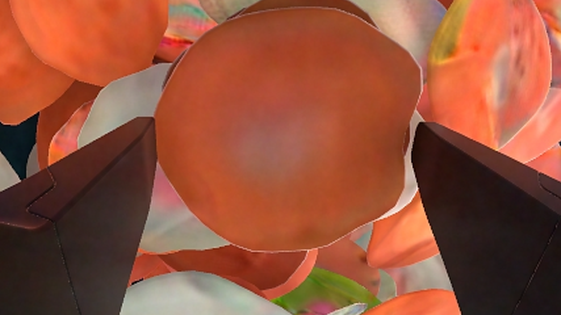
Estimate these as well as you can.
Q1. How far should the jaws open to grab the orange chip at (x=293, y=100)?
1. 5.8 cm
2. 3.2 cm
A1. 1

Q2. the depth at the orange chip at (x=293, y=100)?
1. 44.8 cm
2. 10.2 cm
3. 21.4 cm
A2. 2

